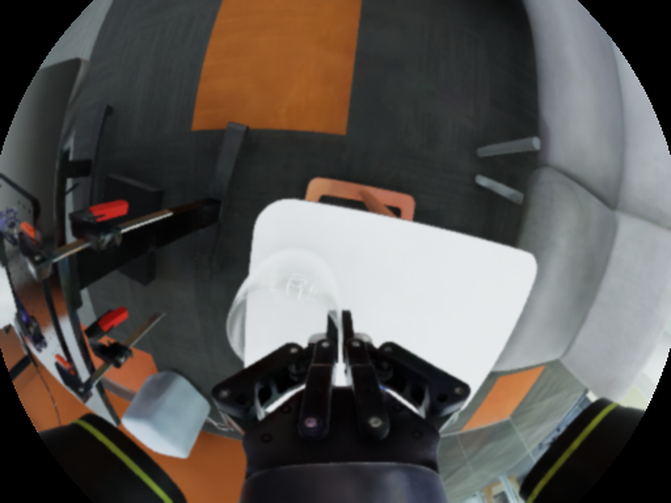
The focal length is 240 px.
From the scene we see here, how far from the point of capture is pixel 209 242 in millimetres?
798

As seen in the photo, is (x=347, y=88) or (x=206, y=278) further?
(x=206, y=278)

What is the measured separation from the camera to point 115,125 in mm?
696

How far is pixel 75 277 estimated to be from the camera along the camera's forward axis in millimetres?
200

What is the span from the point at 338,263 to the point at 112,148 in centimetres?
129.4

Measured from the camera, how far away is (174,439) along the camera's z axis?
780 mm

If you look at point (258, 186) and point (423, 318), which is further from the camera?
point (258, 186)

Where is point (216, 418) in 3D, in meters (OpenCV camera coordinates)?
(-0.841, 1.185, 1.271)

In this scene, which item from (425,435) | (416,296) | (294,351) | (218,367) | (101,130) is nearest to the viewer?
(425,435)

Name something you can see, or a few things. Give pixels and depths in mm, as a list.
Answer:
- blue-grey pouf [184,410]: 953 mm

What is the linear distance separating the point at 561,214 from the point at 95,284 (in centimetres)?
218.1

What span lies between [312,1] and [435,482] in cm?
121.9

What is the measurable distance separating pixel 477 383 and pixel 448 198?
2.340 ft

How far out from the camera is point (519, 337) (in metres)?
0.552

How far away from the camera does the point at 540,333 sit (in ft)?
1.800

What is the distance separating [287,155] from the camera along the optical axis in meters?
0.803

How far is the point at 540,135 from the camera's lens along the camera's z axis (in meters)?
0.470

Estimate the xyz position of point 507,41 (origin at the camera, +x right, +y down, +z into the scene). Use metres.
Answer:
(0.830, -1.013, 0.616)
